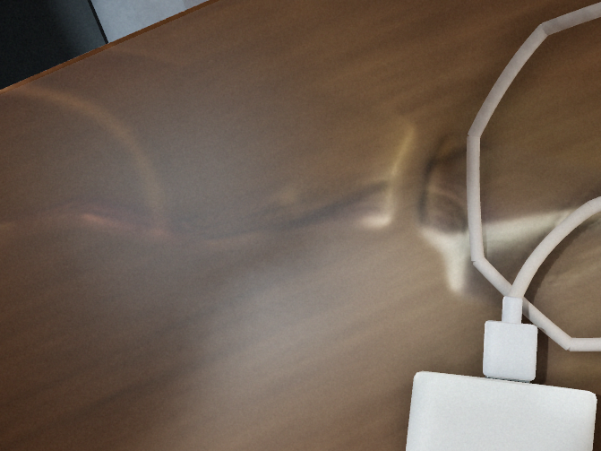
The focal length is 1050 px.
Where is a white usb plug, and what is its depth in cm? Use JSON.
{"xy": [514, 359], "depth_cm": 28.7}
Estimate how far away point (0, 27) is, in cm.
72.4
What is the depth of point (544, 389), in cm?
28.0
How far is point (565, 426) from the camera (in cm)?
27.9
